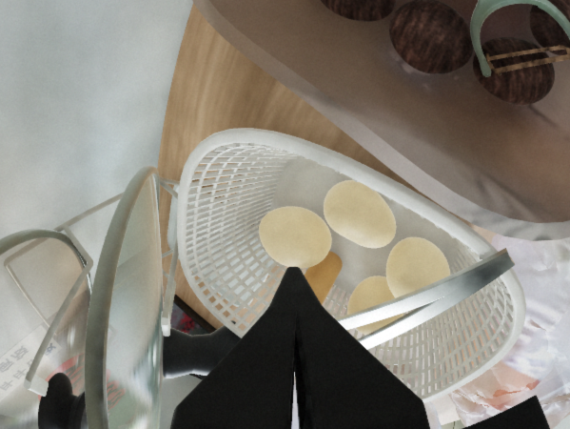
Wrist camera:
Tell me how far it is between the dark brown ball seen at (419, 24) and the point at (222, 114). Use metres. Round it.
around 0.18m
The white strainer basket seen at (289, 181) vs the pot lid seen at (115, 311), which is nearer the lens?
the pot lid
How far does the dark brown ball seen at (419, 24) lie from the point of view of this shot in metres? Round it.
around 0.10m
